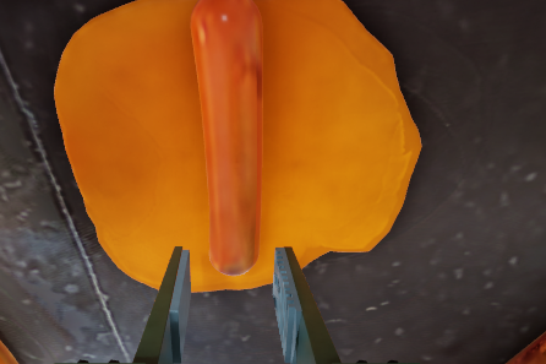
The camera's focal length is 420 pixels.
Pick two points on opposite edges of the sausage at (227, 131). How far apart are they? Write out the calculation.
True size ≈ 2.3 cm
Edges: (203, 131), (262, 131)
Size in the image = 262 - 203 = 59 px
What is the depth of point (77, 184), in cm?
19.8
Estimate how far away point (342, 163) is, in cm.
18.3
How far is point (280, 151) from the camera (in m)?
0.182
